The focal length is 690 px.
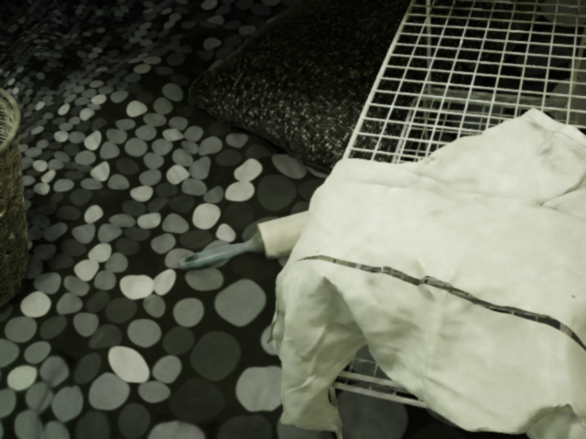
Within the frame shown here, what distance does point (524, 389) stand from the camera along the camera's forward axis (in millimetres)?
547

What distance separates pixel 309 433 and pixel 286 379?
0.216 metres

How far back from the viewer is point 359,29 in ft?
4.240

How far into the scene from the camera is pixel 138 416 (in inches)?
35.63

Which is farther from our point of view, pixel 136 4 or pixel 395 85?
pixel 136 4

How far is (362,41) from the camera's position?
127.0 cm

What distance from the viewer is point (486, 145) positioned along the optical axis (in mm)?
701

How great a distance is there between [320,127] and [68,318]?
0.517 meters

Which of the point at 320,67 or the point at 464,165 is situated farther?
the point at 320,67

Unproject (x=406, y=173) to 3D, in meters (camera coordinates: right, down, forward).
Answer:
(0.111, -0.045, 0.671)

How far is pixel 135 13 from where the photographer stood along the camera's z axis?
169.1 centimetres

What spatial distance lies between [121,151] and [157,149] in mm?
66

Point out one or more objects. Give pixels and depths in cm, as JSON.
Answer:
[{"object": "lint roller", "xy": [274, 240], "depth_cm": 107.5}, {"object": "wire shelf", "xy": [374, 91], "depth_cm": 81.1}, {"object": "white wire rack", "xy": [385, 396], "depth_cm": 73.6}, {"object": "off-white cloth", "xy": [491, 250], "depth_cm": 58.9}]

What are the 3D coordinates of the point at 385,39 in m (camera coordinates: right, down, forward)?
(0.171, -0.331, 1.272)

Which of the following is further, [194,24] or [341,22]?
[194,24]

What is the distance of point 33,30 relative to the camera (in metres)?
1.619

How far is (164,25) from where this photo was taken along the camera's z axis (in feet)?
5.291

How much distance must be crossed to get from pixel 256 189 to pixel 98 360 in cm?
40.4
